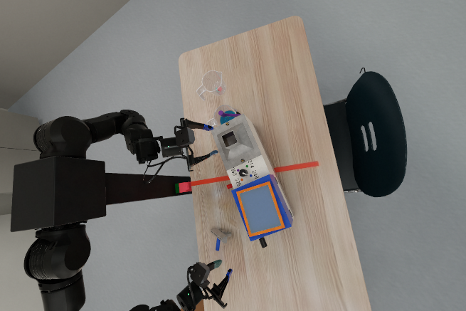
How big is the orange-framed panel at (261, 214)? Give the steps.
Real span ~ 14.0 cm
Edge pixels: (252, 186), (267, 232)
Apparent span = sqrt((267 - 252)**2 + (232 - 186)**2) = 48 px
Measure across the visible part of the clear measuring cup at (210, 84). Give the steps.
Real span ~ 11.8 cm
Edge pixels: (197, 89), (224, 80)
Apparent span = sqrt((224 - 197)**2 + (89 - 80)**2) = 28 px
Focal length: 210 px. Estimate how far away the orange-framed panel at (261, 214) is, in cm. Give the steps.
Distance = focal length * real span / apparent span = 210 * 14.0 / 48 = 61.2 cm
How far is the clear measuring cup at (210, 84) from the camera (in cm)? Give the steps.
Distance = focal length * real span / apparent span = 210 * 11.8 / 28 = 88.5 cm
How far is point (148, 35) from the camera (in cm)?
210.0
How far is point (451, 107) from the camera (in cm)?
131.8
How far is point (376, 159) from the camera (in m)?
0.793
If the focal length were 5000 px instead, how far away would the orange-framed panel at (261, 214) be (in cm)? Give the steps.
Distance = focal length * real span / apparent span = 5000 * 14.0 / 48 = 1458.3 cm
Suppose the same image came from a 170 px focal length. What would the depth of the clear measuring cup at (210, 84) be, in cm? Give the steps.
Distance = focal length * real span / apparent span = 170 * 11.8 / 28 = 71.6 cm
